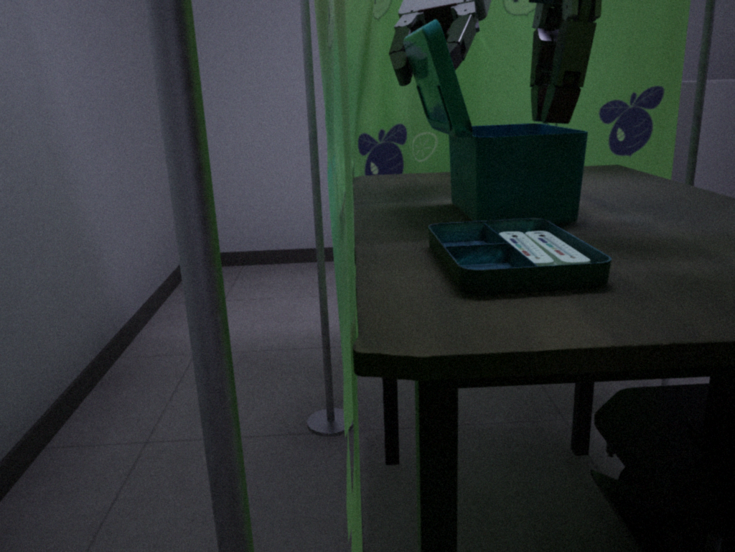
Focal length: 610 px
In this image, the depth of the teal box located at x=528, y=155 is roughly 0.84 metres.
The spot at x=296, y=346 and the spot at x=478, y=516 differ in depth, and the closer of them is the spot at x=478, y=516.
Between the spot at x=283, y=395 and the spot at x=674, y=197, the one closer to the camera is the spot at x=674, y=197.
